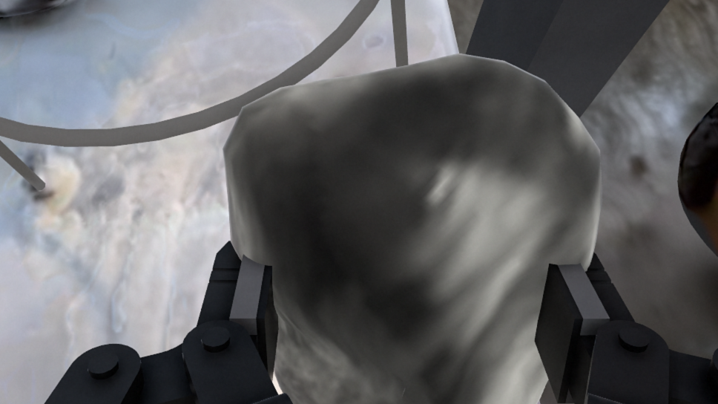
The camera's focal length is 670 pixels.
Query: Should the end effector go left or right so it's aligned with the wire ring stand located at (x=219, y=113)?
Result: left
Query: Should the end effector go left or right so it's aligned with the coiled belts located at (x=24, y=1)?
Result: left
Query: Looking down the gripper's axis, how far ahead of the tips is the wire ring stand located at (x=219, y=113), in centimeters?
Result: 2.2 centimeters
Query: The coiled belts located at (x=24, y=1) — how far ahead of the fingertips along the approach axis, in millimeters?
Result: 191 millimeters
